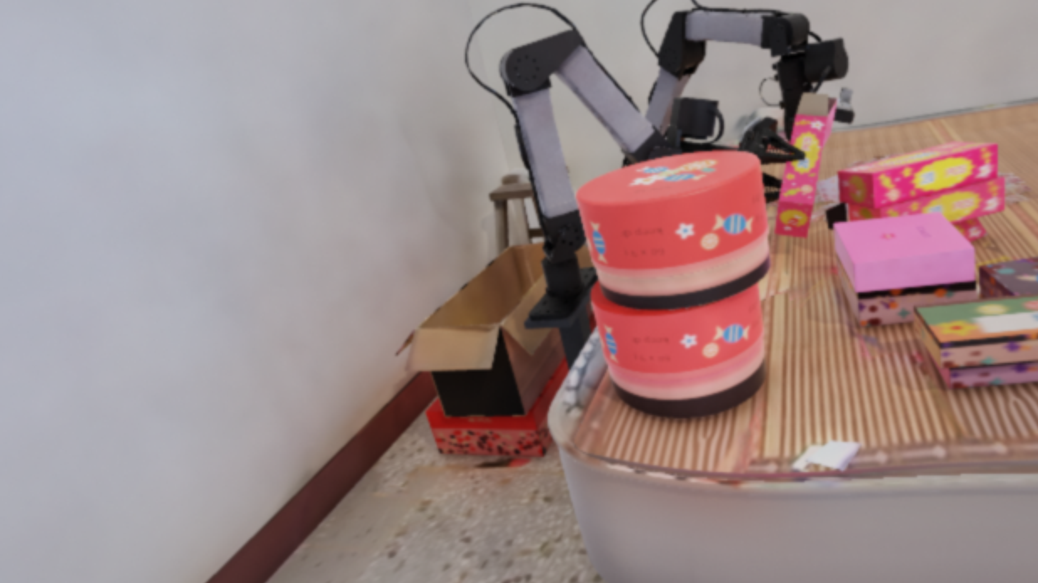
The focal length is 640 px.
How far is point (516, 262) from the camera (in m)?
1.80
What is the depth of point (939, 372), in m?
0.67
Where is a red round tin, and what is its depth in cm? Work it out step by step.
Location: (679, 215)
Edge pixels: (588, 247), (767, 217)
Size in the image = √((767 - 588)² + (247 - 217)²) = 181 px
Actual size ≈ 18.8 cm
Distance = focal length × actual size / size in the image = 640 × 18.8 / 181 = 66.5 cm
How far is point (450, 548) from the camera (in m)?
1.21
